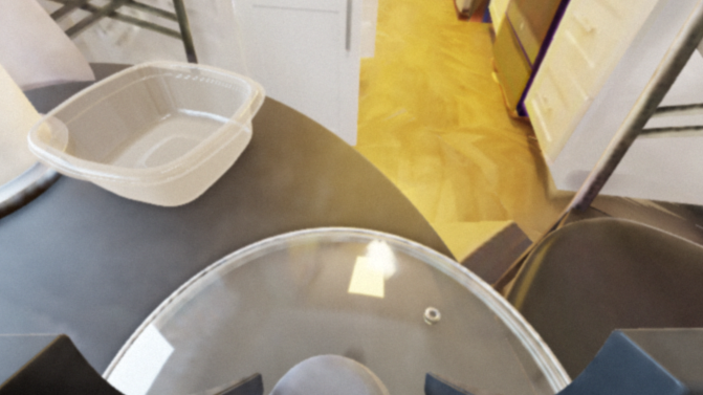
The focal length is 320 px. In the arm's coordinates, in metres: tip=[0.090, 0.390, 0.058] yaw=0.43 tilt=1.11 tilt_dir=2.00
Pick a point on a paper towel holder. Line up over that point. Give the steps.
Paper towel holder: at (3, 202)
Going straight down, the gripper lands at: (343, 389)
Offset right in the image ≈ -0.287 m
Offset up in the image ≈ 0.145 m
Image right, in the arm's axes = (cos(yaw), sin(yaw)) = (cos(0.43), sin(0.43)) = (0.909, 0.417)
Image up, in the arm's axes = (-sin(yaw), cos(yaw)) = (-0.417, 0.909)
Move = offset right × image right + offset up × image up = -0.287 × (0.909, 0.417) + 0.145 × (-0.417, 0.909) = (-0.321, 0.012) m
New position = tip + move = (0.090, 0.390) + (-0.321, 0.012) = (-0.231, 0.402) m
Distance to move = √((-0.321)² + 0.012²) = 0.321 m
Lined up before the move (within 0.02 m)? 0.321 ≥ 0.02, so no
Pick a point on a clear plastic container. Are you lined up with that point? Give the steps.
Clear plastic container: at (190, 121)
Going straight down, the gripper lands at: (343, 389)
Offset right in the image ≈ -0.175 m
Offset up in the image ≈ 0.281 m
Image right, in the arm's axes = (cos(yaw), sin(yaw)) = (cos(0.43), sin(0.43)) = (0.909, 0.417)
Image up, in the arm's axes = (-sin(yaw), cos(yaw)) = (-0.417, 0.909)
Move = offset right × image right + offset up × image up = -0.175 × (0.909, 0.417) + 0.281 × (-0.417, 0.909) = (-0.276, 0.182) m
New position = tip + move = (0.090, 0.390) + (-0.276, 0.182) = (-0.186, 0.572) m
Distance to move = √((-0.276)² + 0.182²) = 0.331 m
Lined up (within 0.02 m)? 0.331 ≥ 0.02, so no
